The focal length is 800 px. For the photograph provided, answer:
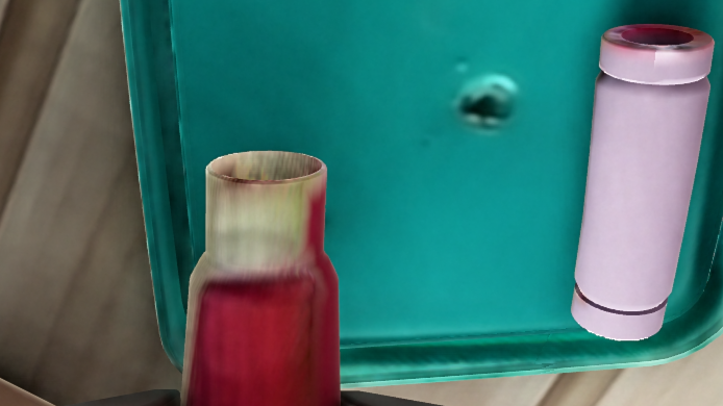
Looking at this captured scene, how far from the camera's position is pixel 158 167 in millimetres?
123

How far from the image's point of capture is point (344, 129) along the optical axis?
0.120 m

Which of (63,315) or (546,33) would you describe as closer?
(546,33)

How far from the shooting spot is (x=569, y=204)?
13.0 centimetres

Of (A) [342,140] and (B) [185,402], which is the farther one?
(A) [342,140]

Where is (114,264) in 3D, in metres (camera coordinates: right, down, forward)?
(-0.043, 0.011, 0.136)

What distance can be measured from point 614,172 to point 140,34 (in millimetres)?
68

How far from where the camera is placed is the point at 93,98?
123 mm

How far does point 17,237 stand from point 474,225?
76 mm

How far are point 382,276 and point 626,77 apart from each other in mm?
48

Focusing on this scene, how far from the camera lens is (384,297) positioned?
0.134m

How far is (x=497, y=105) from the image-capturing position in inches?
4.78

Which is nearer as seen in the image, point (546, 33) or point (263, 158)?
point (263, 158)

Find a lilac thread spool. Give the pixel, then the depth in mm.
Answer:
(637, 186), 113 mm

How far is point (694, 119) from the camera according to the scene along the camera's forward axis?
0.361 ft

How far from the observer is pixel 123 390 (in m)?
0.148

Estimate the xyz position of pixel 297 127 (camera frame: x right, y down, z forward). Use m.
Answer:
(-0.010, -0.011, 0.119)

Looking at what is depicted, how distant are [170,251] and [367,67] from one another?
0.147ft
